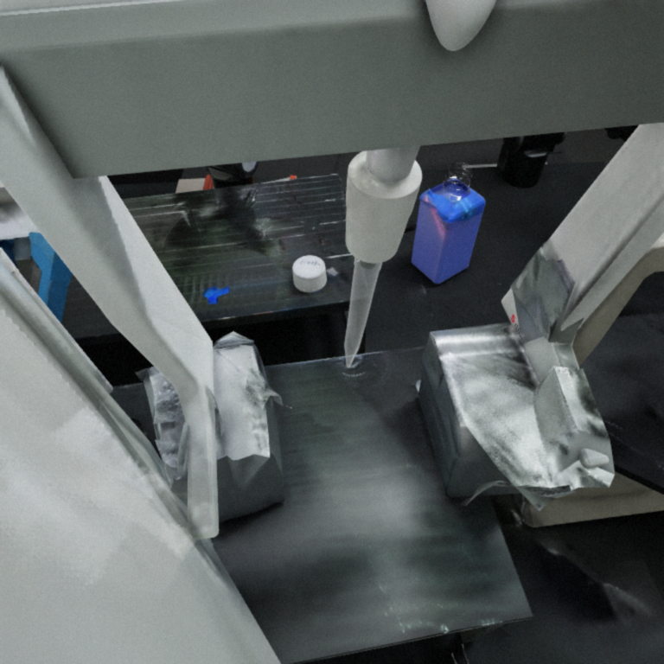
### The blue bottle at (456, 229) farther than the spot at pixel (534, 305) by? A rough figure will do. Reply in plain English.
The gap is 34 cm.

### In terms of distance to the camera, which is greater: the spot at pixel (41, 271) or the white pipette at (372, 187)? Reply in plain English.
The spot at pixel (41, 271) is further.

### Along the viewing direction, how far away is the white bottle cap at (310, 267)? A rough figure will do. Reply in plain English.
Its depth is about 56 cm.

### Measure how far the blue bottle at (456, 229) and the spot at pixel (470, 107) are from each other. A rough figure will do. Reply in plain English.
approx 55 cm

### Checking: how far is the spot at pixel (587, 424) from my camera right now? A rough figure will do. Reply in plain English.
31 cm.

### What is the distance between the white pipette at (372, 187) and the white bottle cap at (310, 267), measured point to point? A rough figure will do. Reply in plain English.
~33 cm

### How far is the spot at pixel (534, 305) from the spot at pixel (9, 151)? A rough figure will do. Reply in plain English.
Approximately 32 cm.

